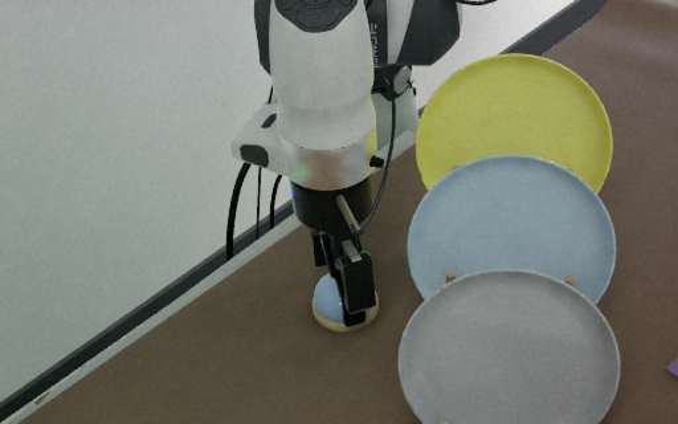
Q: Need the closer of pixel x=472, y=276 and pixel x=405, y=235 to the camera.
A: Pixel x=472, y=276 is closer.
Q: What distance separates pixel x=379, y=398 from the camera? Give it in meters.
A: Approximately 1.102 metres.
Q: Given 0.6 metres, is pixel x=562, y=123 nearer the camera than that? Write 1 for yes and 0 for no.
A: 0
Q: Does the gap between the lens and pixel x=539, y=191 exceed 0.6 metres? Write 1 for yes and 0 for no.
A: 1
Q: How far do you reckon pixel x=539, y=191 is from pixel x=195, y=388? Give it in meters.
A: It's about 0.377 metres.
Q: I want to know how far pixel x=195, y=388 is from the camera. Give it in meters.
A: Looks like 1.126 metres.
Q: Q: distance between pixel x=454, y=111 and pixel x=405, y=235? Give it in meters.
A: About 0.190 metres apart.
